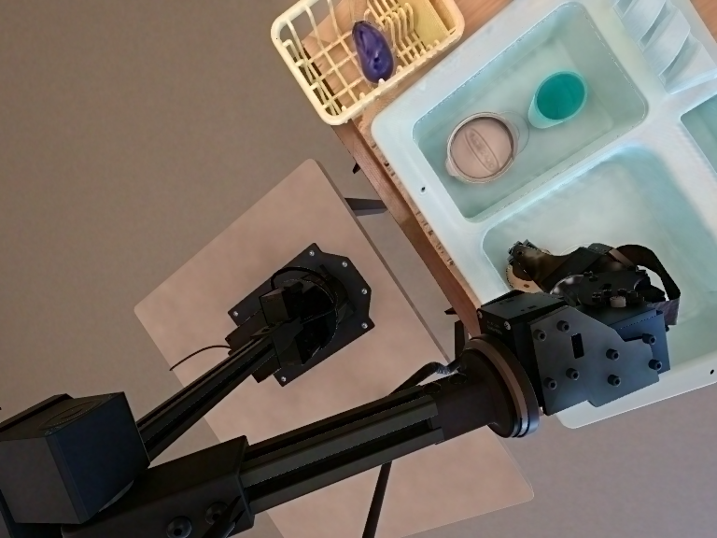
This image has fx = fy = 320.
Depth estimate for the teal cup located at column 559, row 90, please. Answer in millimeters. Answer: Somewhere near 312 millimeters.
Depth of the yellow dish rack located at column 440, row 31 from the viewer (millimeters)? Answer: 343 millimeters from the camera.
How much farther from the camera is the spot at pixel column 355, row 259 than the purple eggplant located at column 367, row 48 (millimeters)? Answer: Just about 118 millimeters.
